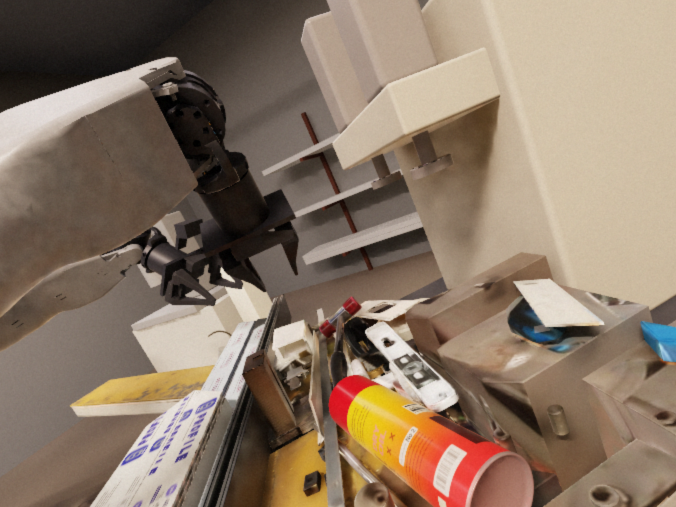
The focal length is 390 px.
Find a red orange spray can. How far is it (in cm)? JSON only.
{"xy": [483, 497], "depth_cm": 27.6}
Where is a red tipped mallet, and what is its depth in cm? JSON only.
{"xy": [339, 319], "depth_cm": 74.8}
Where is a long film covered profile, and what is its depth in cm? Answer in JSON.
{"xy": [231, 360], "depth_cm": 82.8}
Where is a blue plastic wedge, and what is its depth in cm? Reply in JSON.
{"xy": [674, 345], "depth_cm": 28.2}
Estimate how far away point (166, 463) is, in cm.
43.1
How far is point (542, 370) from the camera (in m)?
0.30
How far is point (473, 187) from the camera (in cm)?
52.0
